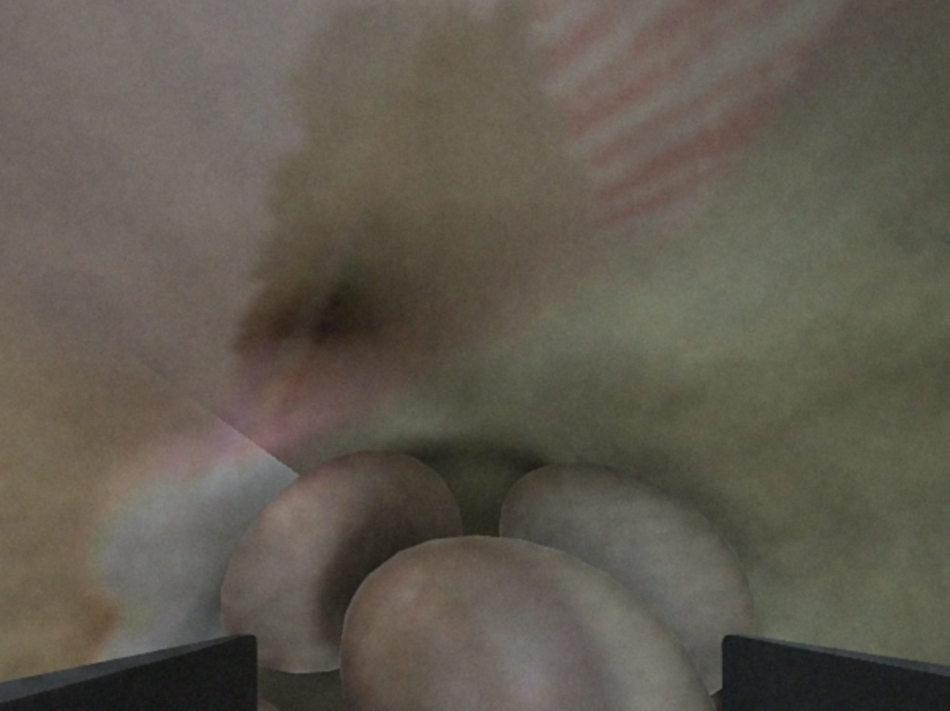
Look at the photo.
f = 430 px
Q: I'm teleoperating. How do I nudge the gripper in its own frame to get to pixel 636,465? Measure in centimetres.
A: right 4.0, up 2.5, forward 4.2
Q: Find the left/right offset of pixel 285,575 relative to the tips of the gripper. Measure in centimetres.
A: left 3.5
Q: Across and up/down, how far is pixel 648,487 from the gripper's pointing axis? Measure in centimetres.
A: right 3.6, up 2.3
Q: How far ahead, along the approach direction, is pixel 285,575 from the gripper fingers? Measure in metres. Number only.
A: 0.017
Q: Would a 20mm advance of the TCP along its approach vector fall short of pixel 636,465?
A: Yes
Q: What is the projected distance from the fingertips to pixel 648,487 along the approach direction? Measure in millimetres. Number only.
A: 27
